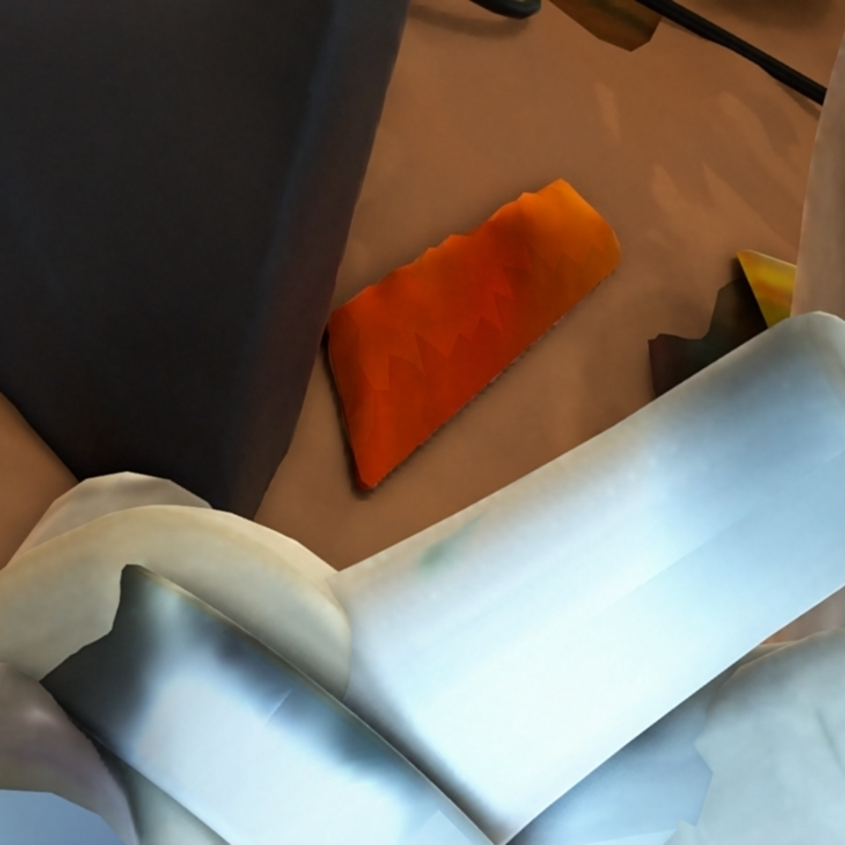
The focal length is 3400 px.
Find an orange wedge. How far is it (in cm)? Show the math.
Location: (506, 276)
Opposite edges: (402, 266), (498, 374)
Span in the image = sqrt((498 - 402)^2 + (374 - 266)^2) = 144 px
True span ≈ 2.6 cm
Depth = focal length * true span / span in the image = 3400 * 2.6 / 144 = 61.4 cm
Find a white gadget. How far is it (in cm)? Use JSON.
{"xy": [508, 686], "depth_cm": 43.7}
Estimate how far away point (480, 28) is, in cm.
67.4
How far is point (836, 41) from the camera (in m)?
0.753
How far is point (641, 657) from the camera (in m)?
0.435
